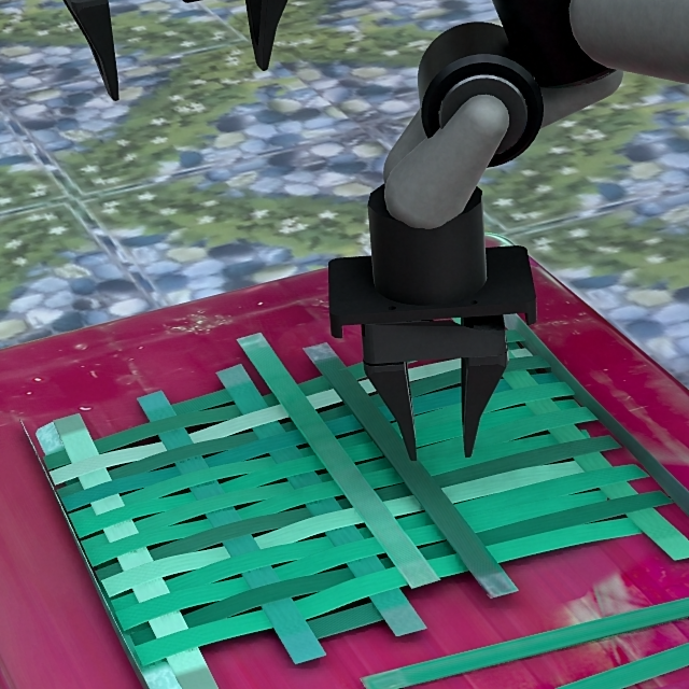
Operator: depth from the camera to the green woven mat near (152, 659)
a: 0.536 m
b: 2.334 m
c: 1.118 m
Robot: c
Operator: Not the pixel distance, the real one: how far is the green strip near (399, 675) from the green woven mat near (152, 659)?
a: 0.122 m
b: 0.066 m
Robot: a
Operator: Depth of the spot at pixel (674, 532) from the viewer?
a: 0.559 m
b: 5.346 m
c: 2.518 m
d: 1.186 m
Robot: d
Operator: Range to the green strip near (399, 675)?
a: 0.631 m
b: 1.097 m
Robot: b
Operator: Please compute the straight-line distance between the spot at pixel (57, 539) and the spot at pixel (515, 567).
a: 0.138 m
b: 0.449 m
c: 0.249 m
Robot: c
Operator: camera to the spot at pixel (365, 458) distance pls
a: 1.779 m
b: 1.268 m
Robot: b
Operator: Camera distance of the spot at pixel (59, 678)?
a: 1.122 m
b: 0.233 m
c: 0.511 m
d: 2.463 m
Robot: a
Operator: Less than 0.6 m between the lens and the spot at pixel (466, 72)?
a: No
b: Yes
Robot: a
